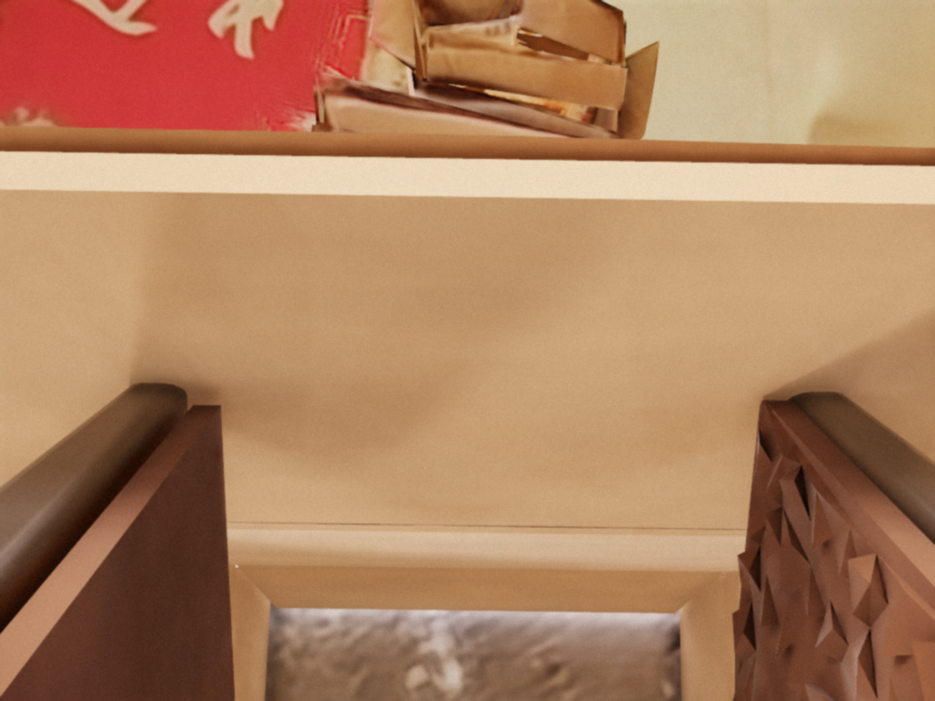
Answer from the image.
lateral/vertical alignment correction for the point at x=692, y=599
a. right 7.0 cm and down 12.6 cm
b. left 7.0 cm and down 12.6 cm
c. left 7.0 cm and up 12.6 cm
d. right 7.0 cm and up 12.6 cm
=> a. right 7.0 cm and down 12.6 cm
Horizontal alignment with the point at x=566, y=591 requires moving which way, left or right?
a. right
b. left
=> a. right
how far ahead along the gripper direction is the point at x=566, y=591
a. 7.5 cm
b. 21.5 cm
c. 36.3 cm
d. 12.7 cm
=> b. 21.5 cm
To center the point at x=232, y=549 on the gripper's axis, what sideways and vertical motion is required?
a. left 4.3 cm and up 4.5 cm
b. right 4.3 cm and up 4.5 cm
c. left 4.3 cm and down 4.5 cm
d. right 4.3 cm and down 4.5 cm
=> c. left 4.3 cm and down 4.5 cm
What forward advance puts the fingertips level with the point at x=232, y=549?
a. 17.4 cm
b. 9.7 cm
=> b. 9.7 cm
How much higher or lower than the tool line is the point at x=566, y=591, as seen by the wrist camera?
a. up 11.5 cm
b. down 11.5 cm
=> b. down 11.5 cm
